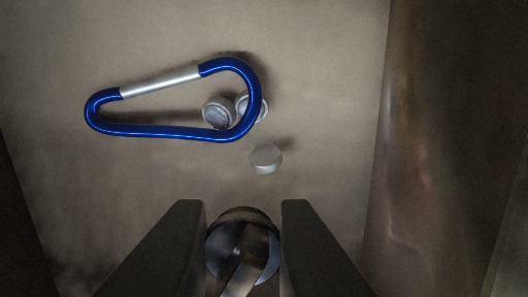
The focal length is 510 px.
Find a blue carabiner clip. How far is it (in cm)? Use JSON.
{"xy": [90, 116], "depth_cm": 12.8}
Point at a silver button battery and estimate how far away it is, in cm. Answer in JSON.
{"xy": [225, 119], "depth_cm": 12.7}
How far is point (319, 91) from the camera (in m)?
0.129
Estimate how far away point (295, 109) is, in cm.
13.2
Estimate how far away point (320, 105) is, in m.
0.132
